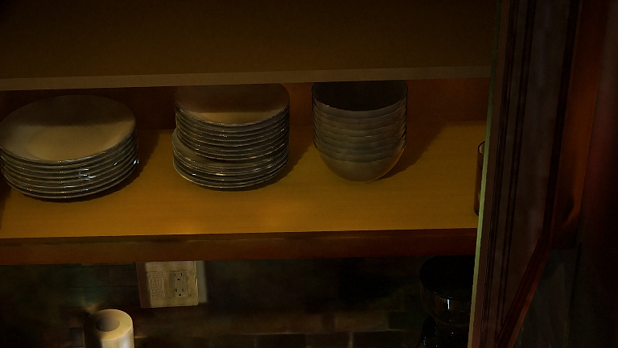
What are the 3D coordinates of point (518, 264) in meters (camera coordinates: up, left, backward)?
(-0.114, -0.265, -1.374)

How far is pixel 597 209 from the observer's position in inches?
62.65

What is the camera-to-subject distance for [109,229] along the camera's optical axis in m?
1.695

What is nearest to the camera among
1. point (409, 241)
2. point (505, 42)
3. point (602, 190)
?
point (505, 42)

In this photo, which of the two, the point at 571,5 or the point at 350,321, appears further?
the point at 350,321

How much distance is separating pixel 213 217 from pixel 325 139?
220 millimetres

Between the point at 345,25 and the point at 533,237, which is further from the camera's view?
the point at 345,25

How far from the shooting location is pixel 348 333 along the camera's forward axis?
224.0cm

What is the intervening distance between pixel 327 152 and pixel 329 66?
8.84 inches

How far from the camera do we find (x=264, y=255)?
1.679m

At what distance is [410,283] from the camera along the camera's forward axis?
2.181 m

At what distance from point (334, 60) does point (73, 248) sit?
49.1 centimetres

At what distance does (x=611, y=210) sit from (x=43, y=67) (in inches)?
33.02

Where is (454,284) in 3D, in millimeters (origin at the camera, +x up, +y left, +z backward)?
(-200, -263, -1970)

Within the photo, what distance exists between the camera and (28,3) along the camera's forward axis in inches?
70.78

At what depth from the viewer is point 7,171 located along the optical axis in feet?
5.732

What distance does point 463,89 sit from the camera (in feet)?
6.404
